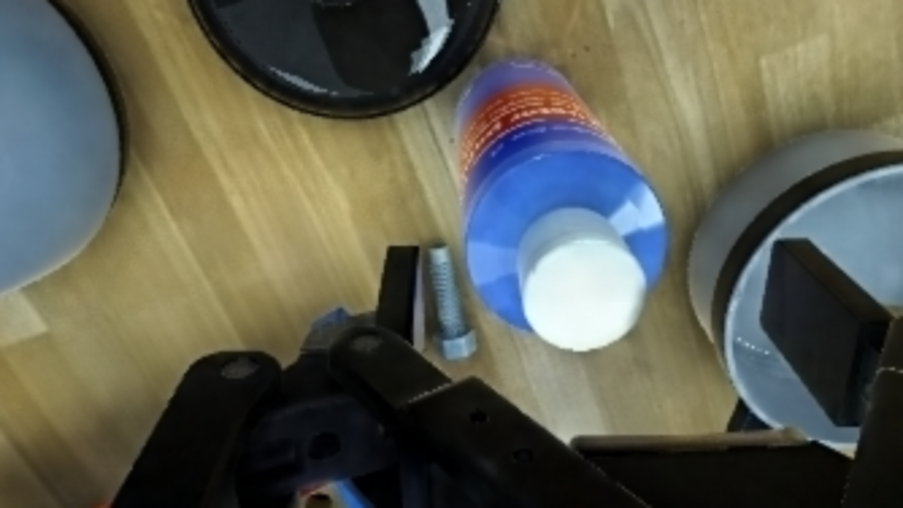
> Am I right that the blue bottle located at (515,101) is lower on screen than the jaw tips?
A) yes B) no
B)
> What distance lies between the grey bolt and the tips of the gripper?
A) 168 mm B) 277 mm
A)
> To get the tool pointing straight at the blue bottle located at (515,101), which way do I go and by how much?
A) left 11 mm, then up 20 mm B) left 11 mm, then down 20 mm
A)
